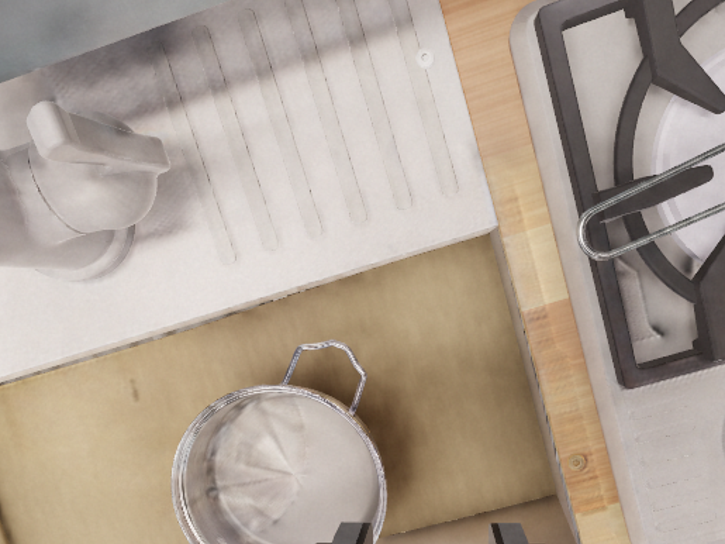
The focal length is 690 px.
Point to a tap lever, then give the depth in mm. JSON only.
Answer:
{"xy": [69, 159], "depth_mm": 199}

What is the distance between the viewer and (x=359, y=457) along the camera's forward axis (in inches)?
12.90

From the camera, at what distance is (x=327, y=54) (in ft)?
0.917

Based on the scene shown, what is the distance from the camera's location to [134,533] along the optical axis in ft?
1.293

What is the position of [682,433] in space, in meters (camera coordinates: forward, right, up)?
(0.249, 0.125, -0.063)

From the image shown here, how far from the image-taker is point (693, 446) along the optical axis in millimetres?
249

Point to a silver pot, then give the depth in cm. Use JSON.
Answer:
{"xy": [294, 468], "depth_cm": 33.3}

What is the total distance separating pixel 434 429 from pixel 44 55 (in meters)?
0.239

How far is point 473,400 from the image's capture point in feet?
1.189

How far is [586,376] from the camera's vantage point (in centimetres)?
26.6

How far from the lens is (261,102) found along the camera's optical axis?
0.930 feet

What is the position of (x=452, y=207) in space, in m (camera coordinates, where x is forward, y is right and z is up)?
(0.273, 0.036, 0.021)

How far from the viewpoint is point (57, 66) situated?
294mm
